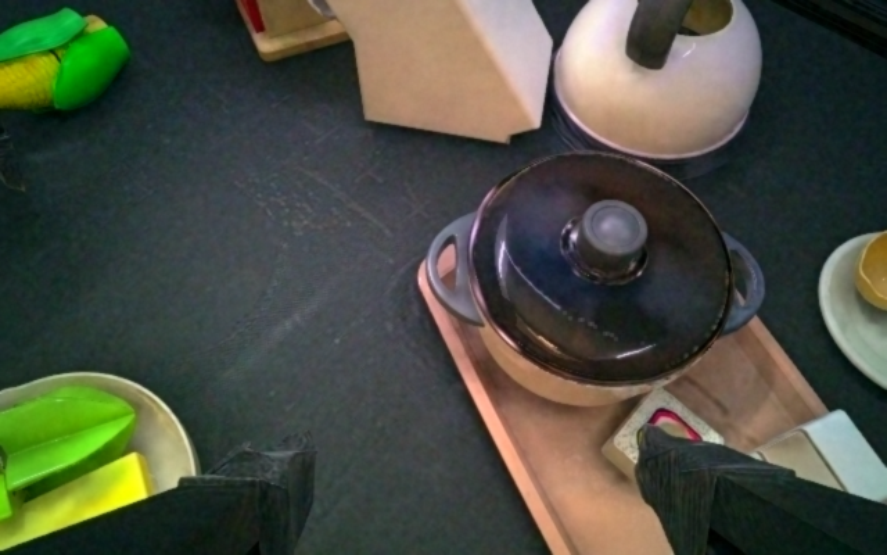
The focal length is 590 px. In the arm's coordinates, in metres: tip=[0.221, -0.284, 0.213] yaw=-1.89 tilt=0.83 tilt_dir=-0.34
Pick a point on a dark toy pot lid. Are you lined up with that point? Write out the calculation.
Dark toy pot lid: pixel (589, 299)
Going straight down, the gripper lands at: (450, 520)
Gap right in the picture ~ 0.054 m
Gap up in the picture ~ 0.078 m
Picture right, in the arm's axes = (cos(yaw), sin(yaw)) = (cos(-1.89), sin(-1.89)) = (-0.314, -0.949)
Picture up, in the arm's axes = (-sin(yaw), cos(yaw)) = (0.949, -0.314)
Move = gap right * picture right + gap up * picture up = 0.054 * (-0.314, -0.949) + 0.078 * (0.949, -0.314) = (0.057, -0.076) m
New position = tip + move = (0.221, -0.284) + (0.057, -0.076) = (0.278, -0.360) m
Distance to move = sqrt(0.057**2 + (-0.076)**2) = 0.095 m
Lined up (within 0.02 m)? 0.095 >= 0.02, so no
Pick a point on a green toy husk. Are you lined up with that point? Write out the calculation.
Green toy husk: pixel (38, 42)
Going straight down, the gripper lands at: (450, 520)
Gap right in the picture ~ -0.233 m
Gap up in the picture ~ 0.249 m
Picture right, in the arm's axes = (cos(yaw), sin(yaw)) = (cos(-1.89), sin(-1.89)) = (-0.314, -0.949)
Picture up, in the arm's axes = (-sin(yaw), cos(yaw)) = (0.949, -0.314)
Move = gap right * picture right + gap up * picture up = -0.233 * (-0.314, -0.949) + 0.249 * (0.949, -0.314) = (0.309, 0.143) m
New position = tip + move = (0.221, -0.284) + (0.309, 0.143) = (0.530, -0.141) m
Distance to move = sqrt(0.309**2 + 0.143**2) = 0.340 m
Lined up (within 0.02 m)? 0.340 >= 0.02, so no
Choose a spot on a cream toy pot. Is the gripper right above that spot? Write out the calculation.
Cream toy pot: pixel (459, 237)
Going straight down, the gripper lands at: (450, 520)
Gap right in the picture ~ 0.003 m
Gap up in the picture ~ 0.118 m
Picture right, in the arm's axes = (cos(yaw), sin(yaw)) = (cos(-1.89), sin(-1.89)) = (-0.314, -0.949)
Picture up, in the arm's axes = (-sin(yaw), cos(yaw)) = (0.949, -0.314)
Move = gap right * picture right + gap up * picture up = 0.003 * (-0.314, -0.949) + 0.118 * (0.949, -0.314) = (0.111, -0.040) m
New position = tip + move = (0.221, -0.284) + (0.111, -0.040) = (0.332, -0.324) m
Distance to move = sqrt(0.111**2 + (-0.040)**2) = 0.118 m
Lined up (within 0.02 m)? 0.118 >= 0.02, so no
